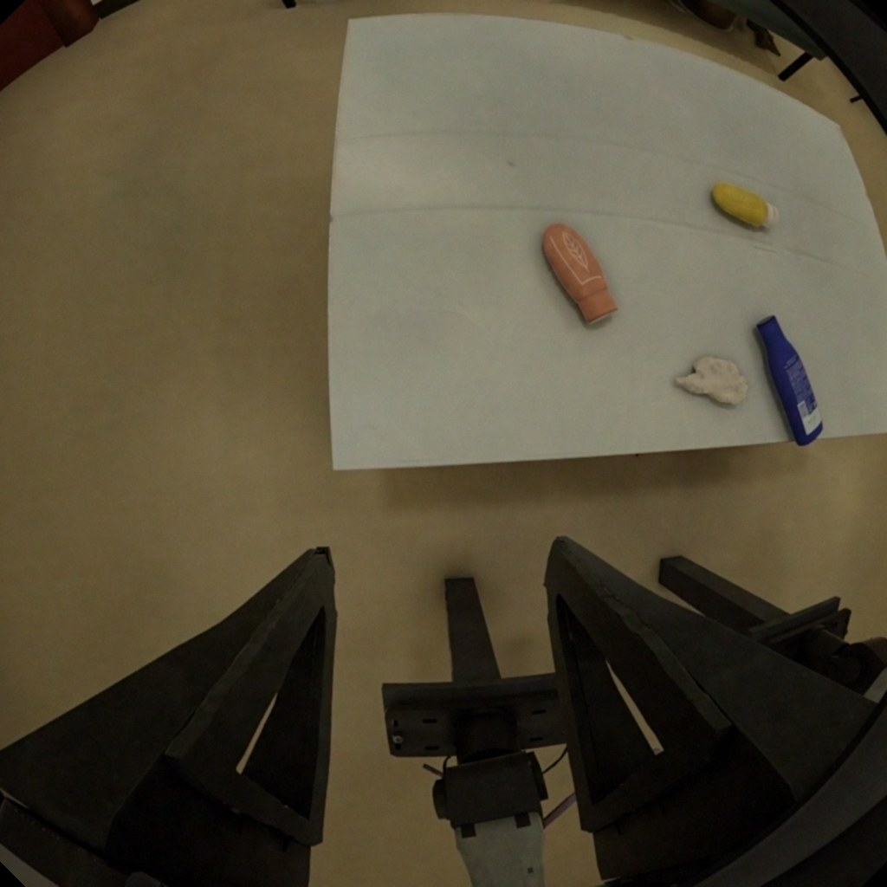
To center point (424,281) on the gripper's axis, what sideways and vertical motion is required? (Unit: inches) 0.1 in left and 0.9 in up
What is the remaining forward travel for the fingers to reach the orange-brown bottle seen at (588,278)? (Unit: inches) about 11.8 in
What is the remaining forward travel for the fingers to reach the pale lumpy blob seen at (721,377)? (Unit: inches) about 10.8 in
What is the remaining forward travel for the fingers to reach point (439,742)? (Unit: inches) about 3.6 in
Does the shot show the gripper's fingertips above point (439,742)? yes
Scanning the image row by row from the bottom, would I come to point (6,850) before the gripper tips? yes
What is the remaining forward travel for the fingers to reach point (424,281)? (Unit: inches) about 12.9 in
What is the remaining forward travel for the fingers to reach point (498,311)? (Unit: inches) about 12.4 in
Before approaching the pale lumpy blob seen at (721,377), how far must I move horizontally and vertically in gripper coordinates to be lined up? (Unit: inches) 11.9 in right and 1.9 in down
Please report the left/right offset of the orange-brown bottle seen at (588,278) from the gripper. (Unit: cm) 14.5 cm right
